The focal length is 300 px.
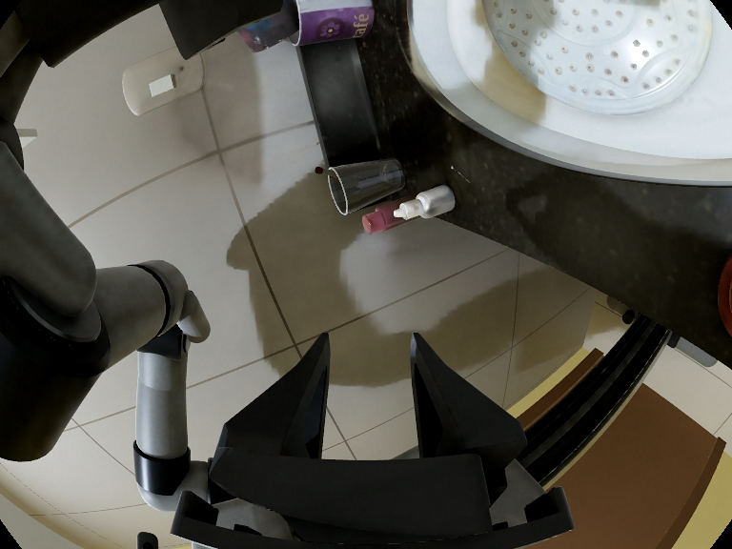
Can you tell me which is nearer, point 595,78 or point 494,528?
point 494,528

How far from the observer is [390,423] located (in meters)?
0.740

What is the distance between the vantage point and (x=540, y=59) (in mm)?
166

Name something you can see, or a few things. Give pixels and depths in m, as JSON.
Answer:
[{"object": "clear drinking glass", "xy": [362, 193], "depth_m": 0.376}, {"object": "white dropper bottle", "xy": [442, 202], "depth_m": 0.312}]

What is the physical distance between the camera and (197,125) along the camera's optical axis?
337 mm

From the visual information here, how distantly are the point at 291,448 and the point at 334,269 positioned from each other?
0.437 metres

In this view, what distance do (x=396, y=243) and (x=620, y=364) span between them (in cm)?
52.2

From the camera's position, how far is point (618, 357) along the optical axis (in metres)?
0.466

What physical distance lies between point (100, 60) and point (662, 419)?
178.9 cm

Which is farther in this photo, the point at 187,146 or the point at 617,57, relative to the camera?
the point at 187,146

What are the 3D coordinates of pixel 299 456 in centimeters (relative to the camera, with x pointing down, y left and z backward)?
(5.7, 2.1, -8.2)

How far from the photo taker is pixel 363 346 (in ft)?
1.955

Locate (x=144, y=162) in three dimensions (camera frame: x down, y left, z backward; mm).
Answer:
(-156, 308, -323)

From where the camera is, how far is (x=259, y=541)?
45 mm

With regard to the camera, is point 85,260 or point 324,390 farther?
point 324,390

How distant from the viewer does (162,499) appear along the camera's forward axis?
10.49 inches

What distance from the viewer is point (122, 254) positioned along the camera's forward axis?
352 millimetres

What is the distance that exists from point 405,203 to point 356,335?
1.104ft
